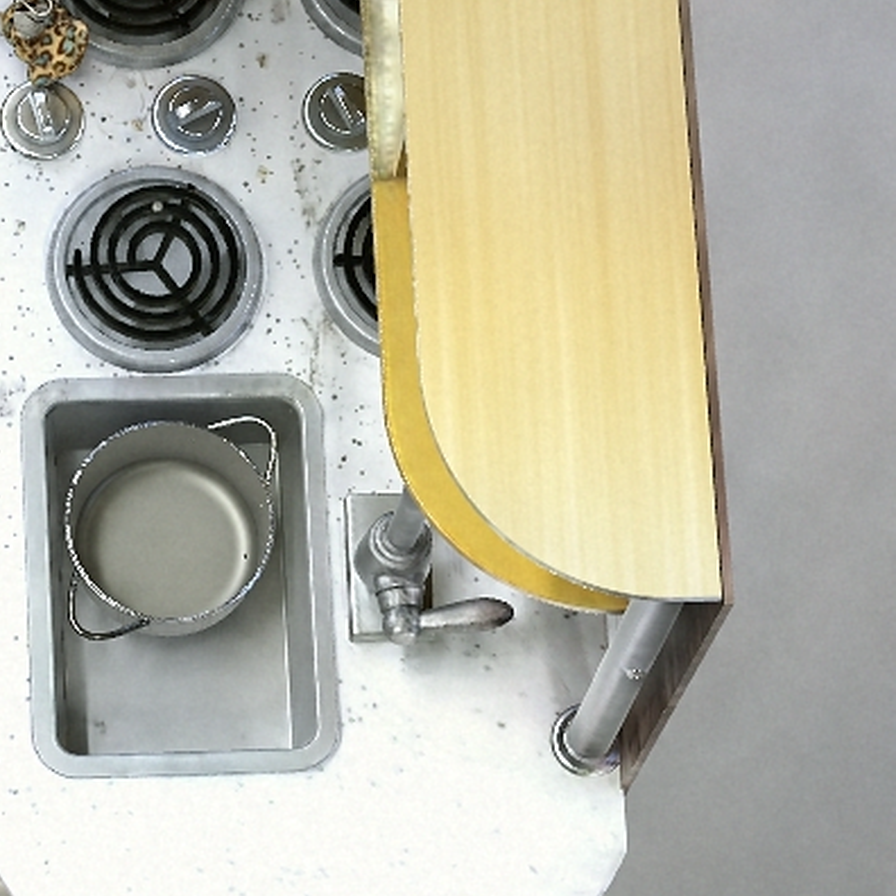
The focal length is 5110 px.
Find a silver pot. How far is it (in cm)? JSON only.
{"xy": [179, 535], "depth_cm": 320.0}
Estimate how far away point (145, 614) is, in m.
3.183
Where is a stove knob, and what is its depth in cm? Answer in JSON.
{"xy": [48, 123], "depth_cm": 318.9}
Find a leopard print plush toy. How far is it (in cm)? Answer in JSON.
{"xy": [55, 44], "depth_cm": 319.5}
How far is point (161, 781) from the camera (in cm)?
308.5
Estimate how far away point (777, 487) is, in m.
3.759
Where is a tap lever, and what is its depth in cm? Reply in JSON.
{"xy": [492, 616], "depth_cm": 306.3}
